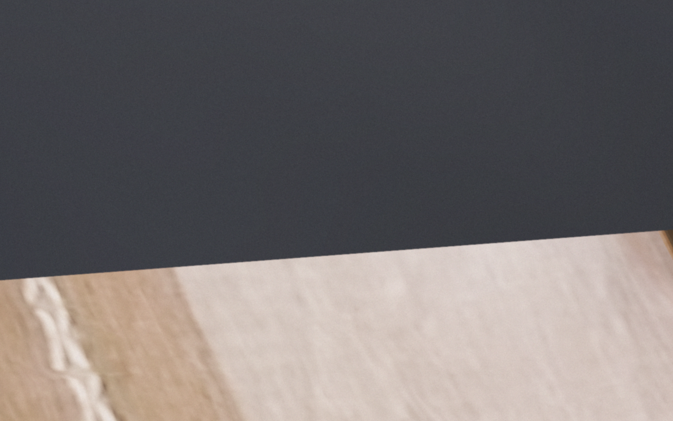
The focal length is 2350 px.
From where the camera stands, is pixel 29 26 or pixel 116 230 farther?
pixel 29 26

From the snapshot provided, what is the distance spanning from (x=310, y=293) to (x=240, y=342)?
4.1cm

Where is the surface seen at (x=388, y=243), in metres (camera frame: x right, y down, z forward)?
(0.018, 0.012, 0.829)

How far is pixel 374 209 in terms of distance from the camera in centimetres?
84.1

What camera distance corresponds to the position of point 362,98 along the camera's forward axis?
0.888 metres

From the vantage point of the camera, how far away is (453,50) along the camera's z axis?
93.4 cm

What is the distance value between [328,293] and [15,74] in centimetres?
15.0

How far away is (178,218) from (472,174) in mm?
133

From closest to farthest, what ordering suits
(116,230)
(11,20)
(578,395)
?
(116,230) → (11,20) → (578,395)

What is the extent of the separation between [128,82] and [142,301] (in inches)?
3.14

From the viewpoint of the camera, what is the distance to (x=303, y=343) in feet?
2.851

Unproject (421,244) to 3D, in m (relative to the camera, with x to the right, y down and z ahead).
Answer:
(0.030, 0.012, 0.836)

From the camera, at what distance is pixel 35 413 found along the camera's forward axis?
0.795 meters

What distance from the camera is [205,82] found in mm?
859

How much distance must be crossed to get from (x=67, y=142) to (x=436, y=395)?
6.87 inches

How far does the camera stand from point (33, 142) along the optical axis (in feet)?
2.621

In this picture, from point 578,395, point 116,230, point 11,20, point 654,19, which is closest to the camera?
point 116,230

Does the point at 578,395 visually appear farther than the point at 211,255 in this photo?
Yes

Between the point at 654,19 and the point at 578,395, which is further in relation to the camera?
the point at 654,19

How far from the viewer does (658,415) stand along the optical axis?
2.982 ft

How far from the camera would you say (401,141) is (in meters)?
0.877

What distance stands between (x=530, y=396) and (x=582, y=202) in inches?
3.02

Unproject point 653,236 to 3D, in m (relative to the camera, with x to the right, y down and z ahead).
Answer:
(0.130, 0.011, 0.965)
